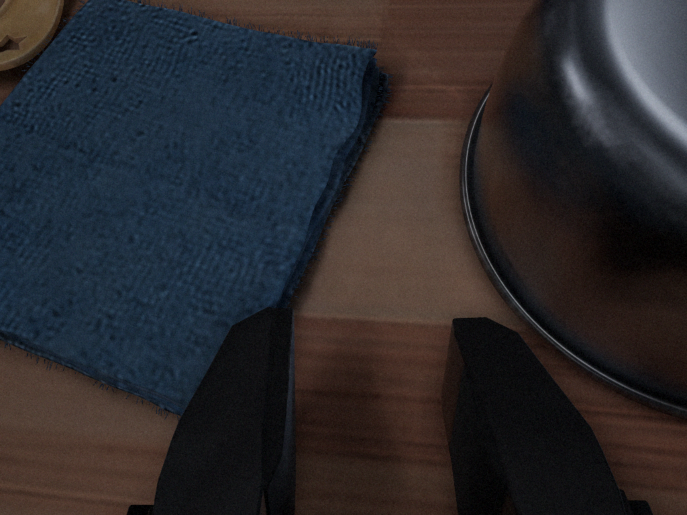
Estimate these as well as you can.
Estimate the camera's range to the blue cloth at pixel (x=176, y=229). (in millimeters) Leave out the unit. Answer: 148
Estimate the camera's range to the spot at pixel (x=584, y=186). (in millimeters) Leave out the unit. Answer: 105
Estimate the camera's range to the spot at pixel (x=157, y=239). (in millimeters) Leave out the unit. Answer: 147
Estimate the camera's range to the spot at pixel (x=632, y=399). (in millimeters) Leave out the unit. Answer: 124
